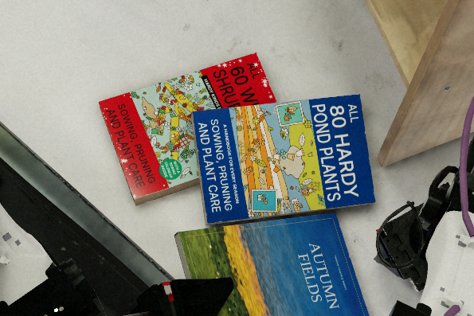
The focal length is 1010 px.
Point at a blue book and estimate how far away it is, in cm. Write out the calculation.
Location: (318, 165)
Endpoints: (197, 168), (367, 147)
Apparent span = sqrt((367 - 197)^2 + (168 - 147)^2) = 171 px
Physical span ≈ 20.1 cm
Distance = focal length * physical span / apparent span = 1010 * 20.1 / 171 = 118.7 cm
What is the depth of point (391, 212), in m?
1.202
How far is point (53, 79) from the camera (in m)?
1.207
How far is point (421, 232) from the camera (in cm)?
92.1
